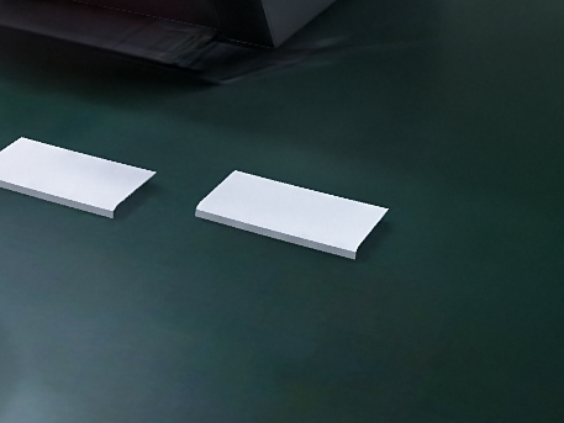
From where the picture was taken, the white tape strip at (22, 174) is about 11.1in away.
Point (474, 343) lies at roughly 8.9in from the camera.
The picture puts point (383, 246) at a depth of 10.1in.
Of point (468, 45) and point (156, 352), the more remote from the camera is point (468, 45).
